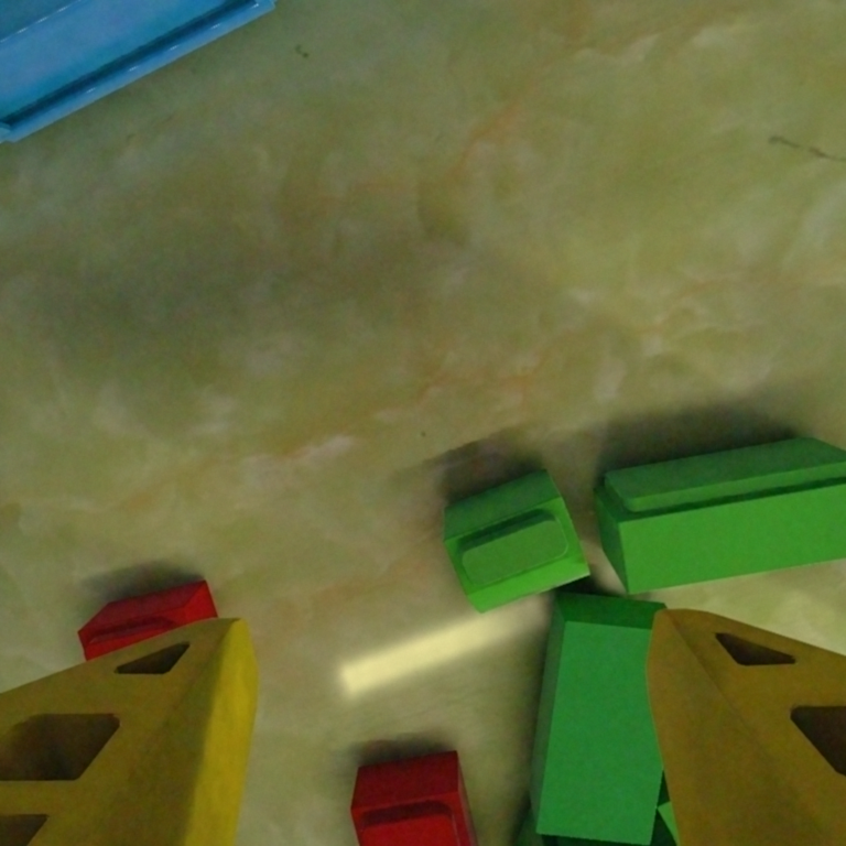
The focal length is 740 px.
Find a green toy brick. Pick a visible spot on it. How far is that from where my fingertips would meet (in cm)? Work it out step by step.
Where the fingertips would meet: at (452, 633), depth: about 9.4 cm
Green toy brick: at (484, 540), depth: about 18.3 cm
Forward = object depth - fingertip depth = 18.3 - 9.4 = 8.9 cm
Right of the fingertips: about 1.1 cm
Down from the fingertips: about 0.2 cm
Distance = sqrt(forward^2 + right^2 + down^2) = sqrt(8.9^2 + 1.1^2 + 0.2^2) = 9.0 cm
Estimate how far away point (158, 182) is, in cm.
20.1
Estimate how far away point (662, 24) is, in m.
0.190
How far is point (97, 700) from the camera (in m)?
0.070
